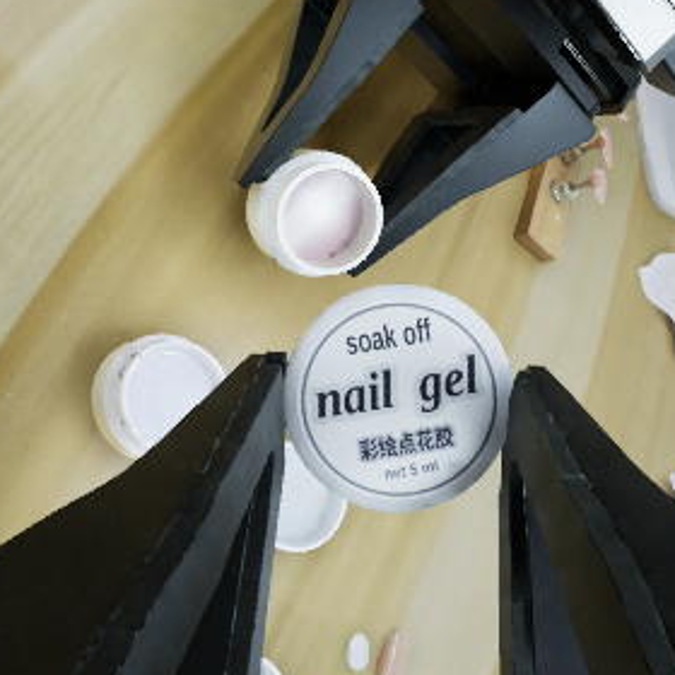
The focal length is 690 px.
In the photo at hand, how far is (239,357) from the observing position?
20.5 cm

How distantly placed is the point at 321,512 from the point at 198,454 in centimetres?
14.7

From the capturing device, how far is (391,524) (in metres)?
0.228

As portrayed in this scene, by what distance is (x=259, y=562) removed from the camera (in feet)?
0.288

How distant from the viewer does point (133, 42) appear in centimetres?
19.6

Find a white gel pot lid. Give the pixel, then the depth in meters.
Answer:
(370, 367), 0.097 meters

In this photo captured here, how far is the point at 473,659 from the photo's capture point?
9.44 inches

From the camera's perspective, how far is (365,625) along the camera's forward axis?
0.217 meters

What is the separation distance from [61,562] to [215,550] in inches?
0.62

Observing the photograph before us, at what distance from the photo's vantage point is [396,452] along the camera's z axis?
0.097m

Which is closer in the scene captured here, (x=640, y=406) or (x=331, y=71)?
(x=331, y=71)

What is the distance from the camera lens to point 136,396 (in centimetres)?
17.0

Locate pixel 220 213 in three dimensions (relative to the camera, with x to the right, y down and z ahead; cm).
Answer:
(-3.6, -3.8, 20.7)

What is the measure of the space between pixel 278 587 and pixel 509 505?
0.131 meters

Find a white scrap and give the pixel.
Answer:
(671, 276)

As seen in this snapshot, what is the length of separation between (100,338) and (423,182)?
0.100 meters

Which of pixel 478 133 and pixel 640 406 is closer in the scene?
pixel 478 133

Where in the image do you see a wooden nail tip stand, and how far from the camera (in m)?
[538, 237], 0.276 m

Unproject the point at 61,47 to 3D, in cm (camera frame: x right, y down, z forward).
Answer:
(-8.5, -8.4, 18.2)
